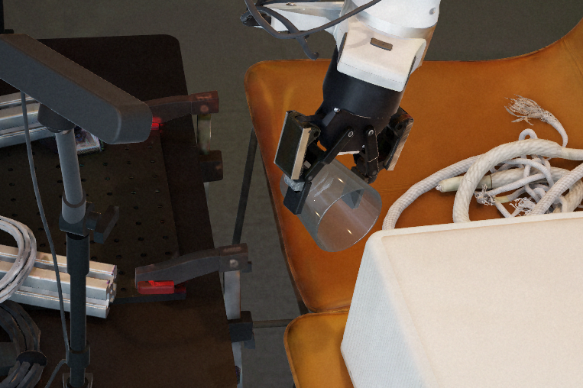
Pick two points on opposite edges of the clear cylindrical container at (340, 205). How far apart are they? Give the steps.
Real size ≈ 7.4 cm
Edge pixels: (313, 239), (362, 179)
Size in pixels = √((362 − 313)² + (239 − 179)²) = 77 px
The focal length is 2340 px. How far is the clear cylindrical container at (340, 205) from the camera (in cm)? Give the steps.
Depth = focal length × real size / size in pixels = 2340 × 7.4 / 77 = 224.9 cm
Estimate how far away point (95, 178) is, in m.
2.513
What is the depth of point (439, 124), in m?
2.816
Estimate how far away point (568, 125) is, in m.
2.822
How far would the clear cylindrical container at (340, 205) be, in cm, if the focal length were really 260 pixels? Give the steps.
Depth = focal length × real size / size in pixels = 260 × 7.4 / 77 = 25.0 cm
